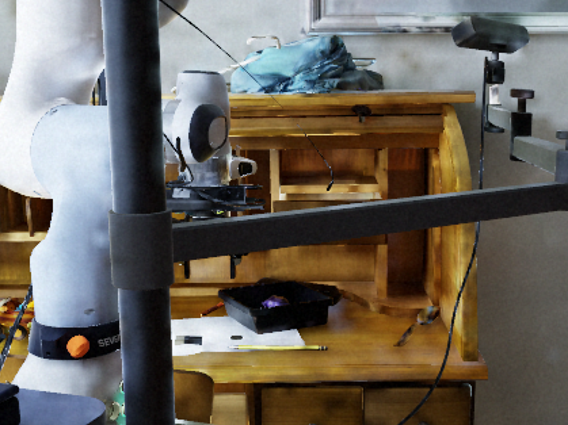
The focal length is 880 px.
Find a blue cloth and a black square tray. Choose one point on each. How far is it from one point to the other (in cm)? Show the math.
Blue cloth: at (320, 65), depth ~ 165.8 cm
Black square tray: at (240, 309), depth ~ 162.6 cm
Gap in the image plane ~ 48.1 cm
Depth gap = 165.8 - 162.6 = 3.2 cm
Distance = sqrt(gap in the image plane**2 + depth gap**2) = sqrt(48.1**2 + 3.2**2) = 48.2 cm
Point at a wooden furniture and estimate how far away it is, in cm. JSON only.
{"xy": [330, 126], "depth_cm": 165.1}
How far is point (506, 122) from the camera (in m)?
1.090
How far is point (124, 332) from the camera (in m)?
0.598
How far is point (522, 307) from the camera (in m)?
2.044
